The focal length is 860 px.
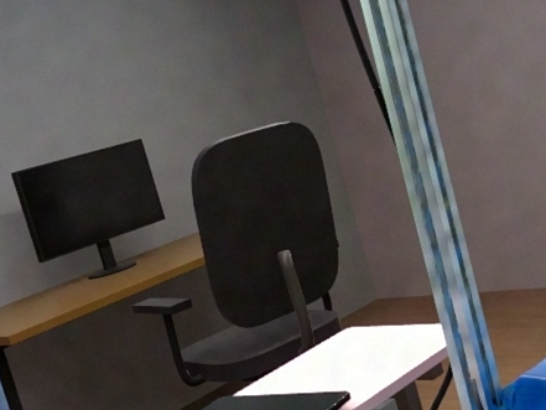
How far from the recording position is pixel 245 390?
4.479ft

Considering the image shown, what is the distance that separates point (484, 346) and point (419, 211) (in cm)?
14.2

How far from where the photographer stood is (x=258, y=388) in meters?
1.360

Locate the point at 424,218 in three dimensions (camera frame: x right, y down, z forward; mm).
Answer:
(140, 13, 799)

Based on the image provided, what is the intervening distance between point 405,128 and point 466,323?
0.188 meters

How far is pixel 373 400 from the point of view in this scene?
117.9 centimetres

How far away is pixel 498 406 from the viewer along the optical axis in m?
0.813

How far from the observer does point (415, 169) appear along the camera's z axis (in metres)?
0.800

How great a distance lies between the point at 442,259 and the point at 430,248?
0.016 meters

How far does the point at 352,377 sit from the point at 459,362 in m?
0.490

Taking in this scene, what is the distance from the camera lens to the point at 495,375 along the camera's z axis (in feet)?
2.670

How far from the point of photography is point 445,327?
810 mm

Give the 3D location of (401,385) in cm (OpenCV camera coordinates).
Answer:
(18.3, 25.7, 122.5)

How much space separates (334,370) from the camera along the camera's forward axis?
1.338 metres

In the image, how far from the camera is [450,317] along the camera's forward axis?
81.1 centimetres

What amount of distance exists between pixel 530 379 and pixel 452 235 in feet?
0.506

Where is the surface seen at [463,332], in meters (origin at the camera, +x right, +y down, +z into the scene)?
(0.176, 0.118, 0.797)
